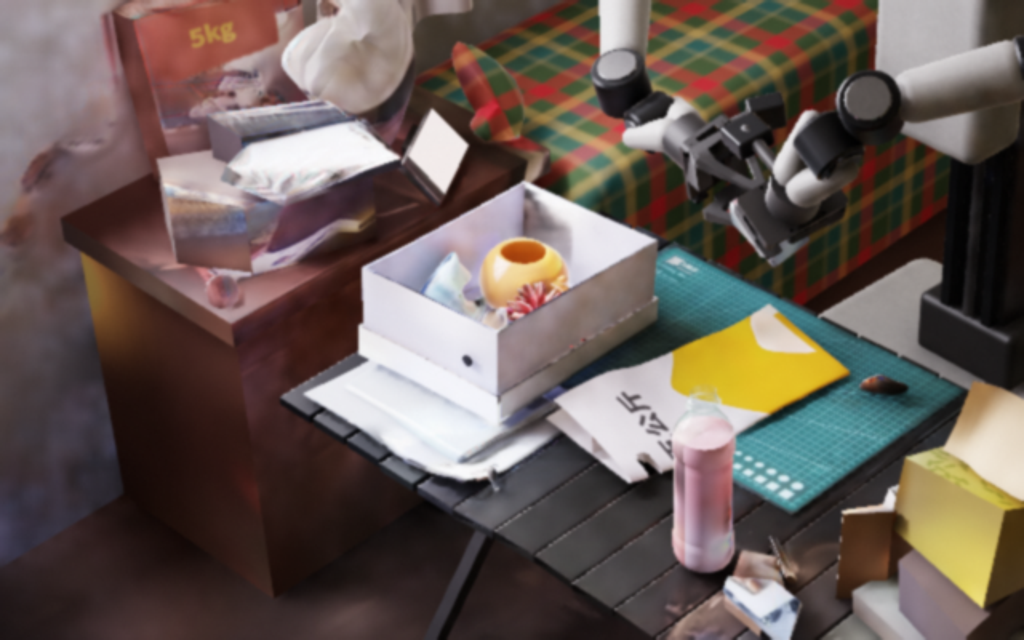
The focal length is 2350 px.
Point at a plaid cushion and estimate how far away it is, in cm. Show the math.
Location: (508, 108)
Edges: (479, 49), (504, 140)
Apparent size = √((504 - 479)² + (140 - 49)²) = 94 px
Physical size ≈ 12.7 cm
Distance = focal length · physical size / apparent size = 2350 · 12.7 / 94 = 317.5 cm
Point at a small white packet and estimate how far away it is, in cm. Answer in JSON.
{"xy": [773, 612], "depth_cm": 229.7}
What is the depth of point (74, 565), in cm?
314.6
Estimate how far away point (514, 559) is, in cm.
311.8
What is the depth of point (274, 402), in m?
2.929
